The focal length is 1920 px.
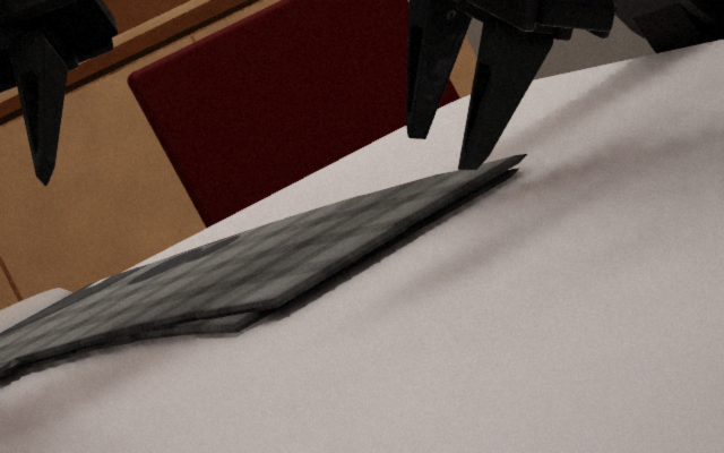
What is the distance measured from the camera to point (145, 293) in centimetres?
100.8

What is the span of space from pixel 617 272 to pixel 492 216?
0.21m

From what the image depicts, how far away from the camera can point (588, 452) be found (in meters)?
0.43

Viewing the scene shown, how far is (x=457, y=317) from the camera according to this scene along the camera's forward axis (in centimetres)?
63.8

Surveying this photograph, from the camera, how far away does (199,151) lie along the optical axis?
2.19 metres

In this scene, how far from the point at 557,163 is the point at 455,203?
1.91 inches

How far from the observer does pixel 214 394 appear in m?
0.70

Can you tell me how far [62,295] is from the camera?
7.129 feet

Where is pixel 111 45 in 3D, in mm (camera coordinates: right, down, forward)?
(-117, -84, 894)

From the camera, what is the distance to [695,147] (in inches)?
28.98

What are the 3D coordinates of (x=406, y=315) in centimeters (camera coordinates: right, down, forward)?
(1.6, 3.2, 68.2)

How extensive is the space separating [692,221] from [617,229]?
4.7 centimetres

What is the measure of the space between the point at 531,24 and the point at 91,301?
0.40 metres

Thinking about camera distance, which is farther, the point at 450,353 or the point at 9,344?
the point at 9,344

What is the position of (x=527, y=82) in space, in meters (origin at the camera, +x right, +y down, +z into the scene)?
(0.071, -0.062, 0.820)

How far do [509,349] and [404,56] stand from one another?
5.875ft

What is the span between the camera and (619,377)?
0.48 metres

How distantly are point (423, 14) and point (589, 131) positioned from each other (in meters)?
0.11

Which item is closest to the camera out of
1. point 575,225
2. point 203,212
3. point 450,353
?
point 450,353

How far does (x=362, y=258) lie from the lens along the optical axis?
0.83 metres

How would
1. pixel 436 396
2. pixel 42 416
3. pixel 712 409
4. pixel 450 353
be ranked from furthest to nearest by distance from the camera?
1. pixel 42 416
2. pixel 450 353
3. pixel 436 396
4. pixel 712 409

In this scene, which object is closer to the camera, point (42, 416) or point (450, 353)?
point (450, 353)

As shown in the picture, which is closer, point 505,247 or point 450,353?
point 450,353
